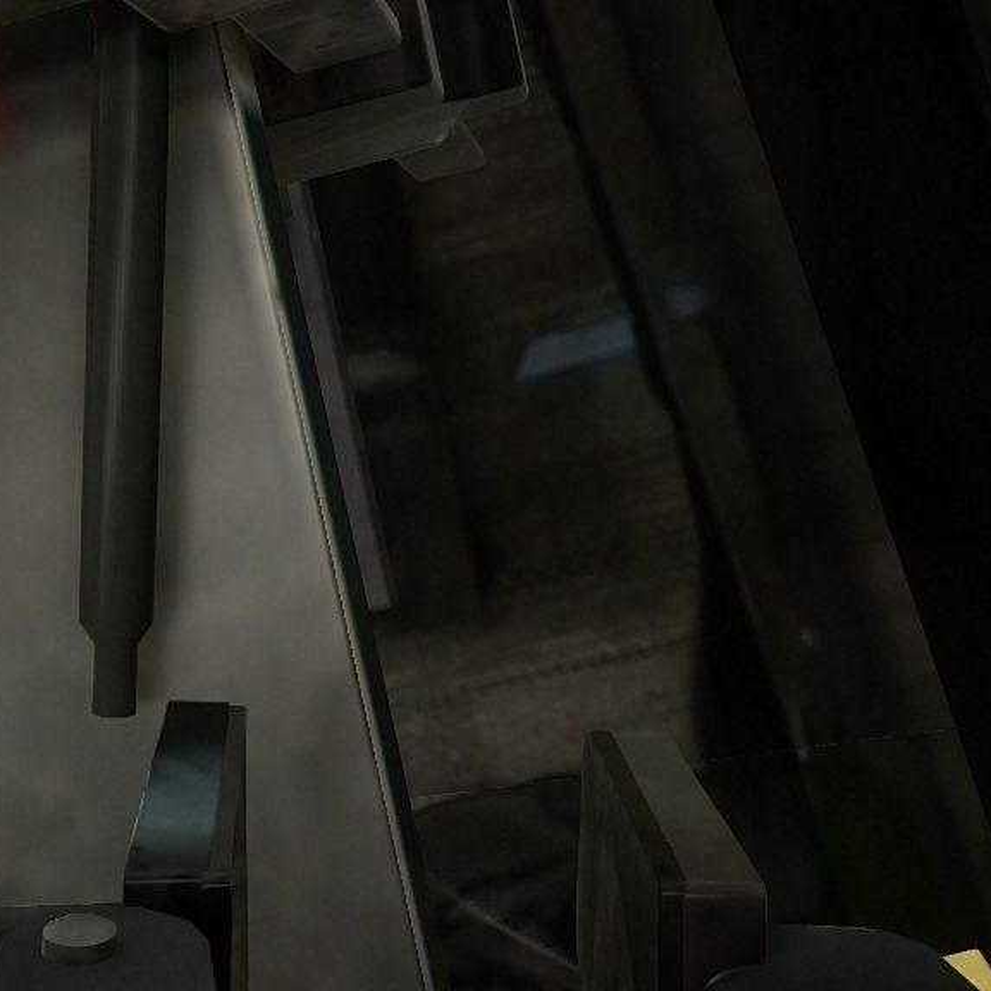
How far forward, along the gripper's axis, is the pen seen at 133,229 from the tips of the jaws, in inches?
2.9 in.
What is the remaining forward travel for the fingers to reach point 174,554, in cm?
I'd say 8.0 cm.
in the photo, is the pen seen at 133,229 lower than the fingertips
No.
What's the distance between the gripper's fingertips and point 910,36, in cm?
That's about 10.2 cm.
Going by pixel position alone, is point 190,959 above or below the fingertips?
In the picture, point 190,959 is below the fingertips.
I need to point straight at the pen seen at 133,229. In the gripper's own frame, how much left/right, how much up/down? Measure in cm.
It's 3.5 cm to the left and 4.9 cm up.
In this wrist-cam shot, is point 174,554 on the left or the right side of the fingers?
Left, judging by the image.
